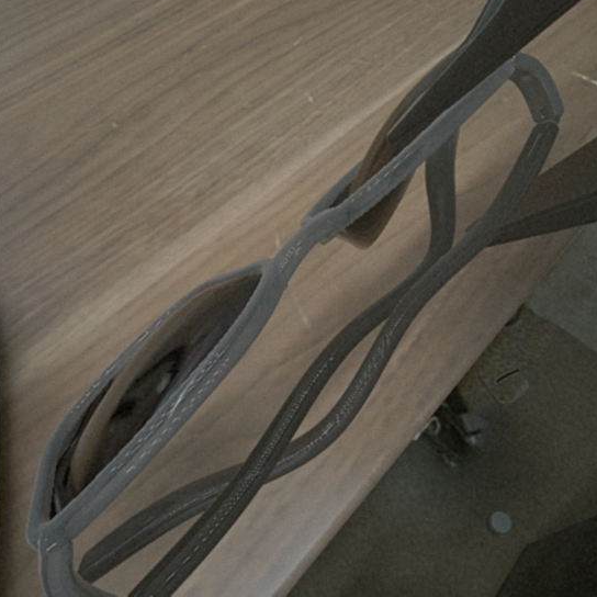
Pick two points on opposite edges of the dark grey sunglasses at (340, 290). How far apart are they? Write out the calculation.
Real size: about 13.6 cm
Endpoints: (39, 575), (556, 86)
Size in the image = sqrt((556 - 39)^2 + (575 - 86)^2) = 712 px
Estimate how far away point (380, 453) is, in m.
0.190
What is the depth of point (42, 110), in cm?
26.8
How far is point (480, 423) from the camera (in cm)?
107.4
